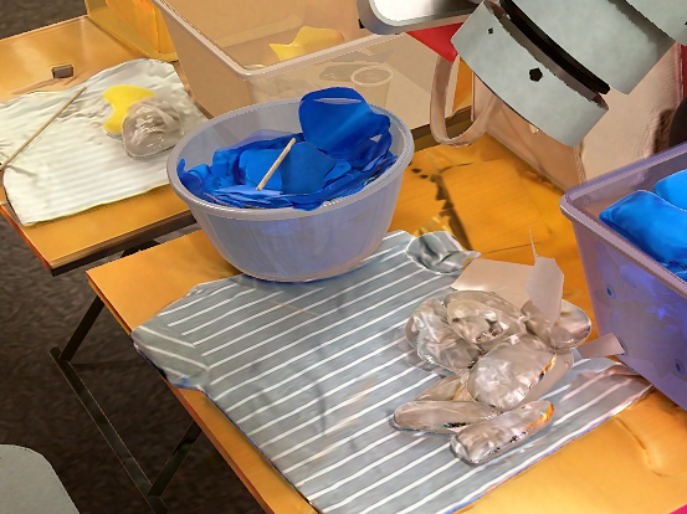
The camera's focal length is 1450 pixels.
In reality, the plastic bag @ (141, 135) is 0.07m wide.
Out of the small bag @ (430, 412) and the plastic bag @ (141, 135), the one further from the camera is the plastic bag.
